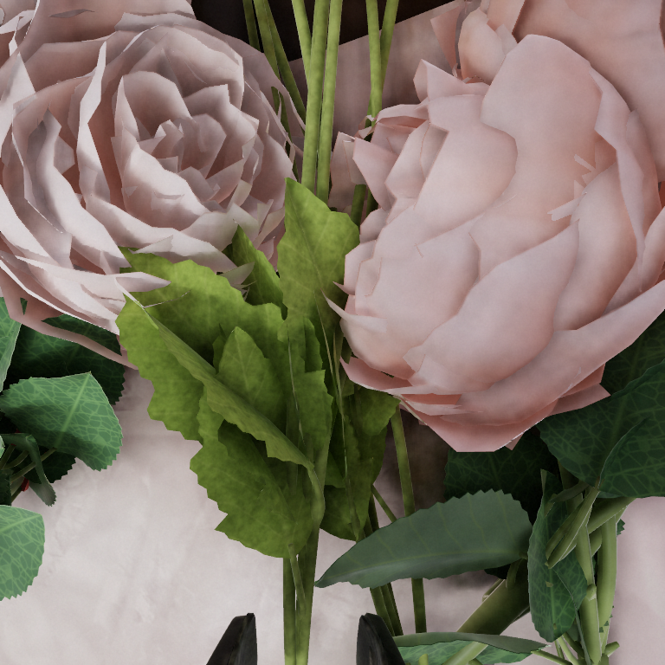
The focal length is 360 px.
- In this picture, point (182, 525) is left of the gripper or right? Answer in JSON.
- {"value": "left"}
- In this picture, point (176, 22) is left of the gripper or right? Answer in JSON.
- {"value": "left"}
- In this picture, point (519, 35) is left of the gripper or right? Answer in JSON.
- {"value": "right"}
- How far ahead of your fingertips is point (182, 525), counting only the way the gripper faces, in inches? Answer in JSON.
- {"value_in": 1.8}
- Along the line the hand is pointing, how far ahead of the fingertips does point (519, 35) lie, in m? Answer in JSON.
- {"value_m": 0.024}
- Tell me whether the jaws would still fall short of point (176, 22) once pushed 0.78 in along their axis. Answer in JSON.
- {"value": true}
